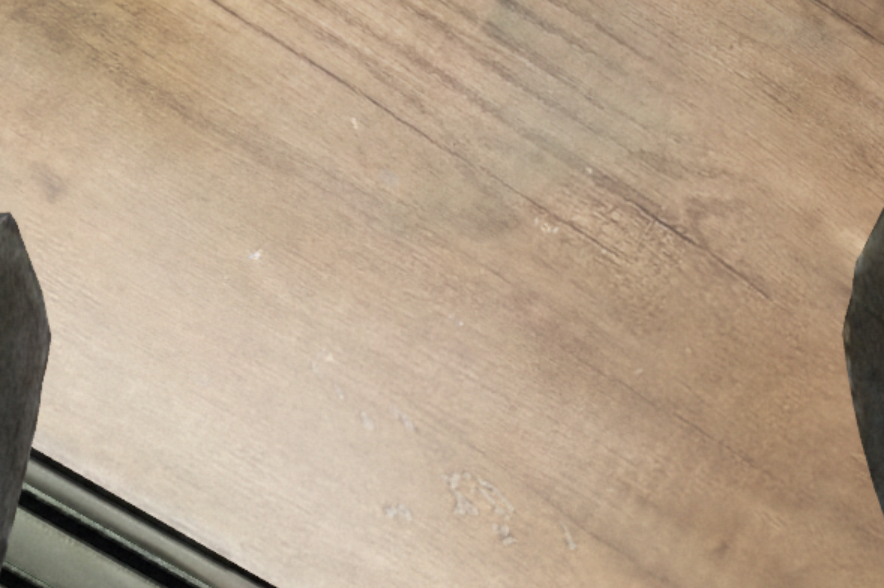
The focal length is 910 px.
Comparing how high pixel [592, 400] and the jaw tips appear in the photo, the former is lower.
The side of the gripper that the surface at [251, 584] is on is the left.
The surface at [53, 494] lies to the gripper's left.
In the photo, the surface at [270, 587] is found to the left of the gripper.
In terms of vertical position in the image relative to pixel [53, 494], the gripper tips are further up.
